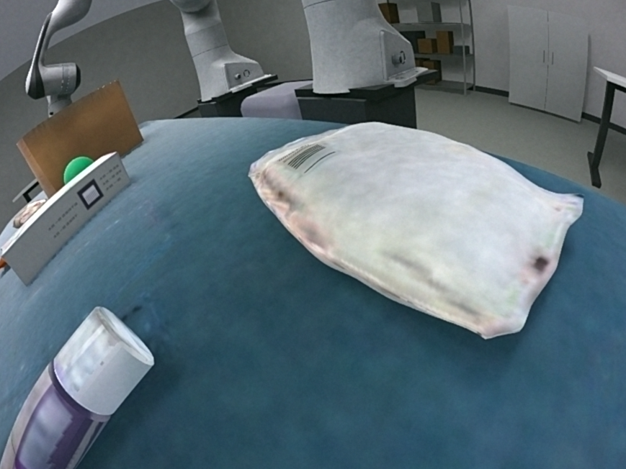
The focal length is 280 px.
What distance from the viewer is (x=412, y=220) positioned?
9.0cm

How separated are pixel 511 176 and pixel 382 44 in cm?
31.9

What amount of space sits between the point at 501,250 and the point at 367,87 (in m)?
0.341

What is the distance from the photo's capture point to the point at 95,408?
65mm

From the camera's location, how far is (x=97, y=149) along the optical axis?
414 millimetres

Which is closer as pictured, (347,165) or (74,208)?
(347,165)

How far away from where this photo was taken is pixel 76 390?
0.201 ft

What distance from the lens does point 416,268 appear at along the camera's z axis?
3.15 inches

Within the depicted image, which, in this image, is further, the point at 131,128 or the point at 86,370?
the point at 131,128

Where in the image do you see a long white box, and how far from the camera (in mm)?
[38,243], 198 mm

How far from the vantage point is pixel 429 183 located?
0.100 metres

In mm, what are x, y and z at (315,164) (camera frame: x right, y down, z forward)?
(1, -34, 134)

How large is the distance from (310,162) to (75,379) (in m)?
0.139

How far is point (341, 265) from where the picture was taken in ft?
0.337

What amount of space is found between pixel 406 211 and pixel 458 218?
0.018 meters

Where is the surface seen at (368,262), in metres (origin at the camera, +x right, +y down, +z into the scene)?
(0.019, 0.009, 0.092)

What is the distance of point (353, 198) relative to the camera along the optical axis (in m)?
0.108

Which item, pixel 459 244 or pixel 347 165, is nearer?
pixel 459 244
